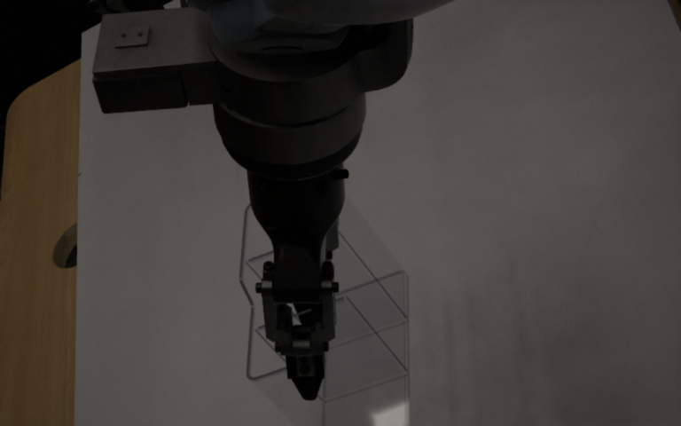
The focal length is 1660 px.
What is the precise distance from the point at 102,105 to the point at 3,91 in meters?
1.97

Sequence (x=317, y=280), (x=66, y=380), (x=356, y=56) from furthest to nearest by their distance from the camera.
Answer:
(x=66, y=380) > (x=317, y=280) > (x=356, y=56)

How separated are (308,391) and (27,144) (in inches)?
24.88

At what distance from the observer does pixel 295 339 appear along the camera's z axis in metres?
0.88

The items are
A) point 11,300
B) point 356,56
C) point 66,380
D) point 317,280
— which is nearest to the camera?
point 356,56

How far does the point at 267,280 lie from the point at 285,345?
46 mm

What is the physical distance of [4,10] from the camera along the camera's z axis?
2.60m

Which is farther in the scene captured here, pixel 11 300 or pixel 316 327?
pixel 11 300

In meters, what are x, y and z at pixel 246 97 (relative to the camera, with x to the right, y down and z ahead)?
(-0.043, -0.053, 0.761)

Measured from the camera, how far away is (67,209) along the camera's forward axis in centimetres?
138.8

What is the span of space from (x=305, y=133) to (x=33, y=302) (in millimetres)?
614

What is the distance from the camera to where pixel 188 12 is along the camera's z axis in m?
0.79

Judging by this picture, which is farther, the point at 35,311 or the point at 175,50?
the point at 35,311

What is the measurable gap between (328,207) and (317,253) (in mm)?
26

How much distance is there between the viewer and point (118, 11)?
1151 mm

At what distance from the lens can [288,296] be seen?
84.2 centimetres

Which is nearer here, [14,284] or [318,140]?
[318,140]

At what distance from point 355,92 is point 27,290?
640mm

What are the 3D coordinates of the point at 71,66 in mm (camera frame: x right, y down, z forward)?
(-248, -135, 1529)

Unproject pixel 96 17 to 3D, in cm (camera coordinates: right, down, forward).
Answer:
(-38.1, -30.5, 259.0)

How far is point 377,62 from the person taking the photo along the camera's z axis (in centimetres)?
76.6

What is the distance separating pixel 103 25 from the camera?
31.10 inches

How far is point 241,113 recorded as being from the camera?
0.77m
